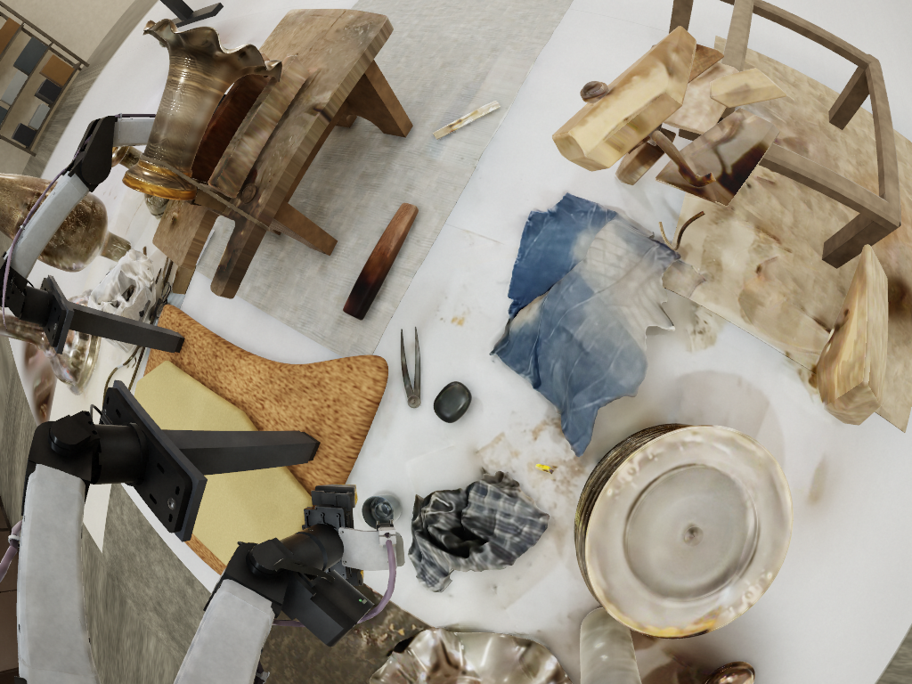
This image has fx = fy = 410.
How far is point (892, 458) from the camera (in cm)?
42.9
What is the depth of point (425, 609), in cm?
62.0
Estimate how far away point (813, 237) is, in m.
0.543
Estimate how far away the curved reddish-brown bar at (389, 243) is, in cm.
76.2
